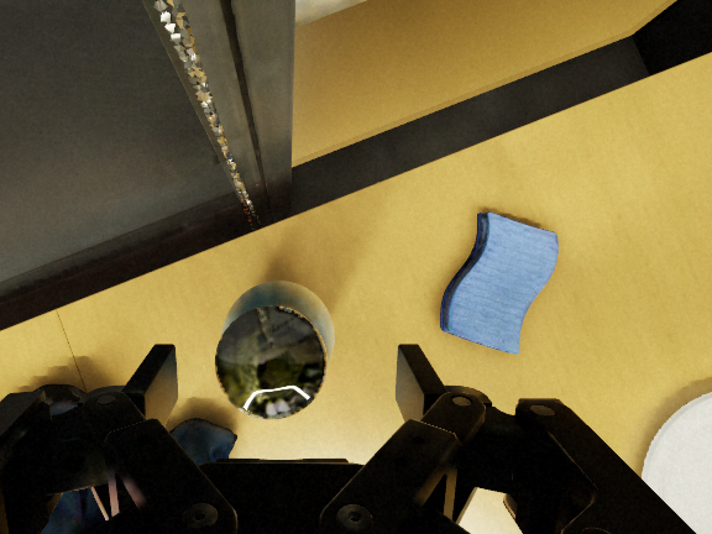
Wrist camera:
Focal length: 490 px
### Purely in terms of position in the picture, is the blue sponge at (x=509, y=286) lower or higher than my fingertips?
higher

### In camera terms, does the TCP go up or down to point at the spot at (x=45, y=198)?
up

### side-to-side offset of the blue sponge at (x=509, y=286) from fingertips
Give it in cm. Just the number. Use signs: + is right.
18.4

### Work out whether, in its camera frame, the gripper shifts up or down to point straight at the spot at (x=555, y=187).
up

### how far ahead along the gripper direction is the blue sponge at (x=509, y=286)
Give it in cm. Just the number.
22.7

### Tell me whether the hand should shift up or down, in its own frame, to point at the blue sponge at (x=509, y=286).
down

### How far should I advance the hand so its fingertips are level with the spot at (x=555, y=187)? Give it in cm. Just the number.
27.7

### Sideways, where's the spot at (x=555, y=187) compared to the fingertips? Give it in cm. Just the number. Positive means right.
23.8

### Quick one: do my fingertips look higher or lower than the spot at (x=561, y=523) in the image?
higher

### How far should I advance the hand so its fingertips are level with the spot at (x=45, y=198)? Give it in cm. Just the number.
15.4

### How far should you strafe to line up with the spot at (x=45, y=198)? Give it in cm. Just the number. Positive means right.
-15.9

